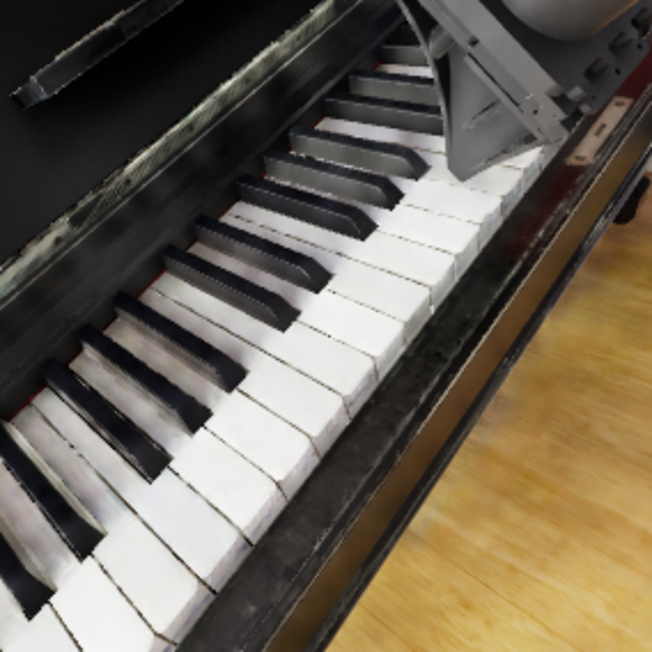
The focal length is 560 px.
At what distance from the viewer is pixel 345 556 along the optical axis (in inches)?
10.02

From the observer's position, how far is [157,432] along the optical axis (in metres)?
0.257

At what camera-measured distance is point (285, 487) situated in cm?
24.4

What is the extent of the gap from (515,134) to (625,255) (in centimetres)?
107.0

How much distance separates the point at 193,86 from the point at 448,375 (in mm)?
208

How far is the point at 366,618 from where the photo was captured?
894 mm

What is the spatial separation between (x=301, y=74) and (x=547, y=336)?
2.924 feet

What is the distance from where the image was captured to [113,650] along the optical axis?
0.204 m

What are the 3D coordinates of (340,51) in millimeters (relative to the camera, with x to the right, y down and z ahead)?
(4, -197, 390)

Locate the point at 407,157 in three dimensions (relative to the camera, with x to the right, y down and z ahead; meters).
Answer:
(0.040, -0.099, 0.328)

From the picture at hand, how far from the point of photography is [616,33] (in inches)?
9.23

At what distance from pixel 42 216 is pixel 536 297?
0.885ft

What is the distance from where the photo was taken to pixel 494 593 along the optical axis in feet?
2.955

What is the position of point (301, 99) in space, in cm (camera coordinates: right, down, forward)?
(-2.2, -15.7, 37.3)

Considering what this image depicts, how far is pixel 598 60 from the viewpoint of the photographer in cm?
23.0

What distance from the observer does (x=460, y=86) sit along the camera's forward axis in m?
0.274
